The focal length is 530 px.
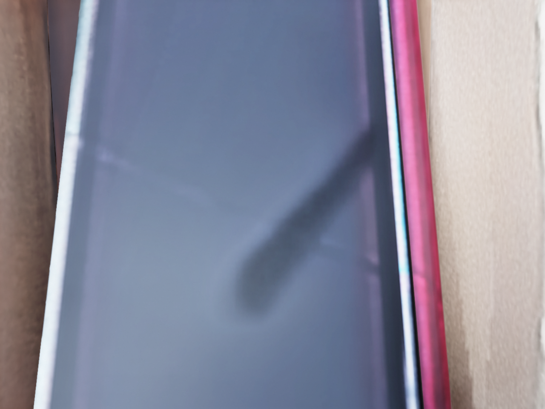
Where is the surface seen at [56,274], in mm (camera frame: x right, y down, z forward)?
(-46, 15, 112)

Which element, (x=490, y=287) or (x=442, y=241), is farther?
(x=442, y=241)

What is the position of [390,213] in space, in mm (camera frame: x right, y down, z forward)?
(26, 2, 116)

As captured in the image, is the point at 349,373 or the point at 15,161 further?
the point at 15,161

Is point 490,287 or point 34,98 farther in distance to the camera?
point 34,98

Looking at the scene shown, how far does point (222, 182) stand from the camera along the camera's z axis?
0.12 metres

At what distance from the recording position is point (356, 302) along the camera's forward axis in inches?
4.34

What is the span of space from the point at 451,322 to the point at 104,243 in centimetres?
8.6

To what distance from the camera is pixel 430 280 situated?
11.4 cm

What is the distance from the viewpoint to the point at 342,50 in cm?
12.8

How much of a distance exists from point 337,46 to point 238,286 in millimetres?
62

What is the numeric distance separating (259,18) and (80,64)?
44mm

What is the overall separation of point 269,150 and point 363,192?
0.91 inches

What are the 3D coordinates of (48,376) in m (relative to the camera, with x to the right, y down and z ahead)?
(-0.045, 0.034, 0.106)

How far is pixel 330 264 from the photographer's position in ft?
0.37

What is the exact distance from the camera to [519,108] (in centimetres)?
9.9

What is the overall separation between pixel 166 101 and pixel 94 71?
1.9 centimetres

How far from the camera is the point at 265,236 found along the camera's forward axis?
114 mm

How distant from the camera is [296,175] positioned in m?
0.12

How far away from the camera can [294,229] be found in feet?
0.38
